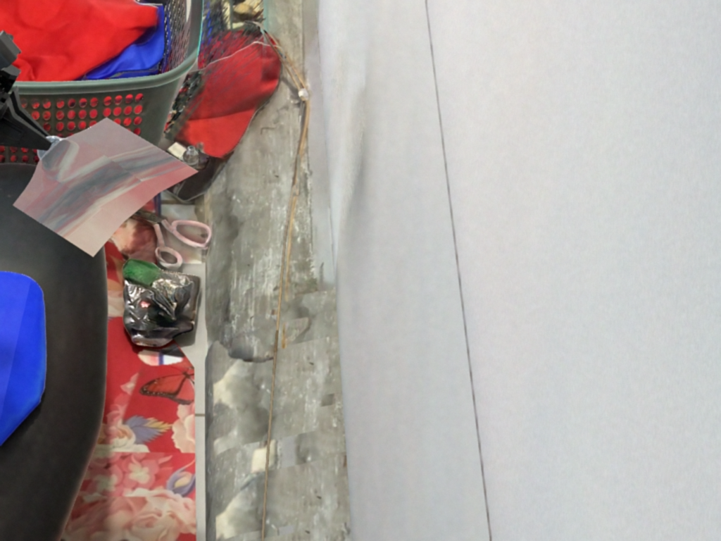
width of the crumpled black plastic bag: 0.4 ft
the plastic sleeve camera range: 7.8 ft
